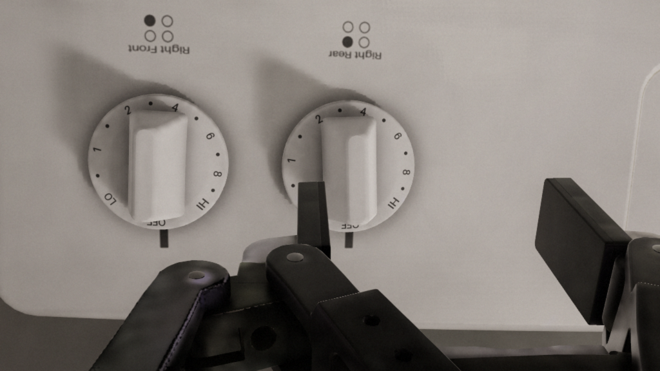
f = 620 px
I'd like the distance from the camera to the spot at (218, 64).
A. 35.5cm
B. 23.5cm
B.
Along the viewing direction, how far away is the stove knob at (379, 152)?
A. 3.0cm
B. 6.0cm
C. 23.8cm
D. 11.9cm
C.
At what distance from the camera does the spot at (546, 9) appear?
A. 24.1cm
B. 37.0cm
A.
